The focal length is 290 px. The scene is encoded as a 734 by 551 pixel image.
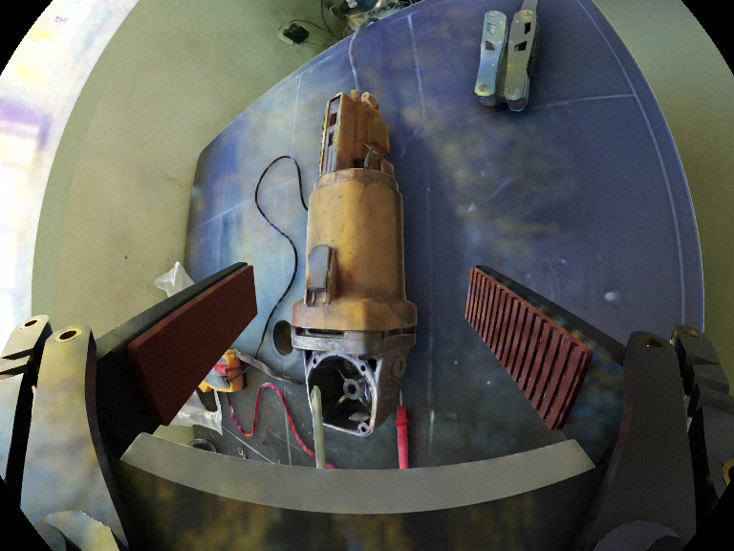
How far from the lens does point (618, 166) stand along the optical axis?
0.13 metres

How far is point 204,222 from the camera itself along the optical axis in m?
0.48

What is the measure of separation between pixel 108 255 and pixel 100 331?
0.15 meters

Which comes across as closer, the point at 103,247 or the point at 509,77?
the point at 509,77

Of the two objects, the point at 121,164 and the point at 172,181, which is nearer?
the point at 121,164

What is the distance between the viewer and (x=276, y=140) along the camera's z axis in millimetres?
353

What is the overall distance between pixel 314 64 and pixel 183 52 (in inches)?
21.93

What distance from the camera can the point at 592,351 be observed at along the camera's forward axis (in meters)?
0.04

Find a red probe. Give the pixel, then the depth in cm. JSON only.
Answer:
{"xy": [403, 446], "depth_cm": 20.2}

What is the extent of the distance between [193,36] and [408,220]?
0.88 m

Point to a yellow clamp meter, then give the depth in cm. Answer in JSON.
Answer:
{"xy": [237, 360], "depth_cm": 34.7}

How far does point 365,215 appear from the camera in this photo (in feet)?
0.58

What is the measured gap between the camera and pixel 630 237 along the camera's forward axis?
126mm

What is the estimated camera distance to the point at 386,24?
25.4 centimetres

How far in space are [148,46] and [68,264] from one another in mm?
571

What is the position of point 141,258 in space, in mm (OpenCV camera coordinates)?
(-483, -36, 485)

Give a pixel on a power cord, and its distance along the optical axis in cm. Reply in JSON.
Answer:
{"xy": [360, 91], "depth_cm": 23.0}

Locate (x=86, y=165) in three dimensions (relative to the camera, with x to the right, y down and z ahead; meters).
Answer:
(-0.582, -0.229, 0.361)

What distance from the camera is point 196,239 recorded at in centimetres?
50.1
